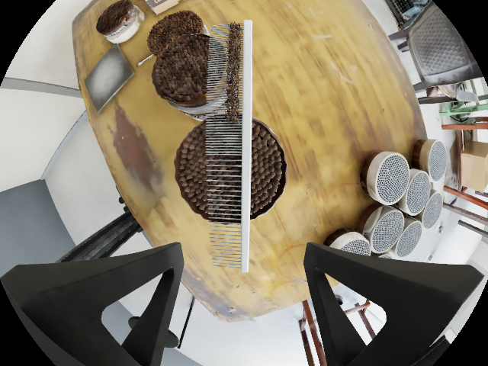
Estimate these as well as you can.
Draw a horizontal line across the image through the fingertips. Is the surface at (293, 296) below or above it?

below

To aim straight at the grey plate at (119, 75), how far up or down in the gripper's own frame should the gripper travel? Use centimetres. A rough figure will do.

up 19

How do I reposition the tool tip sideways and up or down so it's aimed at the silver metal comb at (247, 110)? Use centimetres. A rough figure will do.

right 0, up 7

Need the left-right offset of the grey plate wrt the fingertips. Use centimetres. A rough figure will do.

left 22

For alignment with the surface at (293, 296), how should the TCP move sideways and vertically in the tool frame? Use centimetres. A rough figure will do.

right 11, down 25

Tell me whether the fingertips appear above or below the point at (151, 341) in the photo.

above

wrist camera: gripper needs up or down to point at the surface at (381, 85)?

up

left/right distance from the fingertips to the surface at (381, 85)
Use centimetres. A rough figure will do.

right 25

